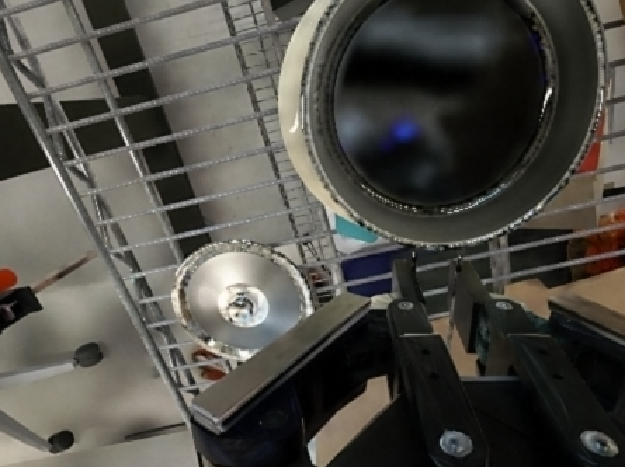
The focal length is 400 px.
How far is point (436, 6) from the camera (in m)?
0.142
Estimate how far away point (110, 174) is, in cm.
95.6
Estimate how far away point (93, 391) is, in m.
1.209
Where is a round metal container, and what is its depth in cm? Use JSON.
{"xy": [406, 93], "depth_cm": 15.3}
